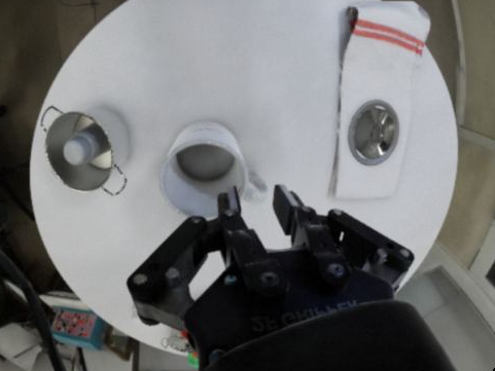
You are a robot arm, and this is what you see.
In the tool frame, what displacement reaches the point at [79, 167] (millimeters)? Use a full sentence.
The gripper should go 211 mm left, 14 mm down and 114 mm forward.
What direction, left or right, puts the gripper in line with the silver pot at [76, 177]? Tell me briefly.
My answer: left.
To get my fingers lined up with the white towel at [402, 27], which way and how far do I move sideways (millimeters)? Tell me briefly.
My estimate is 231 mm right.
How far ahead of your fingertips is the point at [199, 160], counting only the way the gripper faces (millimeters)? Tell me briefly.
130 mm.
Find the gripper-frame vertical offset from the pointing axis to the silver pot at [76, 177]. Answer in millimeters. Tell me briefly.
The gripper should go 20 mm down.
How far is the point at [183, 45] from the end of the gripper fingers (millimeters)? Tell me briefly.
It's 198 mm.
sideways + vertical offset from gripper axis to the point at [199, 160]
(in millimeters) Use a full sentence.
It's 47 mm left and 14 mm down in the gripper's frame.
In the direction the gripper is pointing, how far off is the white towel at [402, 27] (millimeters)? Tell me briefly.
I'd say 101 mm.
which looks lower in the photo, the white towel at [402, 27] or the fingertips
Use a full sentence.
The fingertips are lower in the photo.
